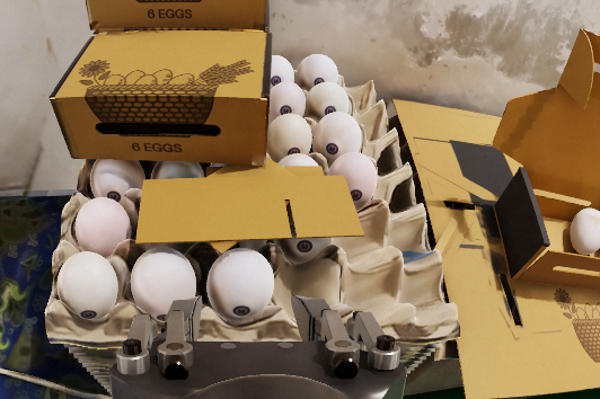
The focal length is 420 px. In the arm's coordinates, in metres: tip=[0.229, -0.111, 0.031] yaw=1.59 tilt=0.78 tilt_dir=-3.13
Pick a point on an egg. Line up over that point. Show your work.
Egg: pixel (239, 283)
Where the gripper would land: (244, 326)
Error right in the picture: about -0.003 m
Error up in the picture: about 0.014 m
Picture right, in the arm's axes = (cos(yaw), sin(yaw)) = (cos(1.59), sin(1.59)) = (-0.019, 1.000)
Picture up, in the arm's axes = (-sin(yaw), cos(yaw)) = (-1.000, -0.019)
Move = error right * picture right + error up * picture up = -0.003 * (-0.019, 1.000) + 0.014 * (-1.000, -0.019) = (-0.014, -0.003) m
Goal = tip + move = (0.229, -0.111) + (-0.014, -0.003) = (0.215, -0.114) m
Distance to move = sqrt((-0.014)^2 + (-0.003)^2) = 0.014 m
Lined up to begin with (within 0.02 m)? 0.014 < 0.02, so yes
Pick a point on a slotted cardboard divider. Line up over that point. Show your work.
Slotted cardboard divider: pixel (265, 201)
Where the gripper would land: (244, 326)
Error right in the picture: about 0.015 m
Error up in the picture: about 0.070 m
Picture right, in the arm's axes = (cos(yaw), sin(yaw)) = (cos(1.59), sin(1.59)) = (-0.019, 1.000)
Picture up, in the arm's axes = (-sin(yaw), cos(yaw)) = (-1.000, -0.019)
Move = error right * picture right + error up * picture up = 0.015 * (-0.019, 1.000) + 0.070 * (-1.000, -0.019) = (-0.070, 0.014) m
Goal = tip + move = (0.229, -0.111) + (-0.070, 0.014) = (0.159, -0.097) m
Distance to move = sqrt((-0.070)^2 + 0.014^2) = 0.071 m
Lined up to begin with (within 0.02 m)? 0.071 >= 0.02, so no
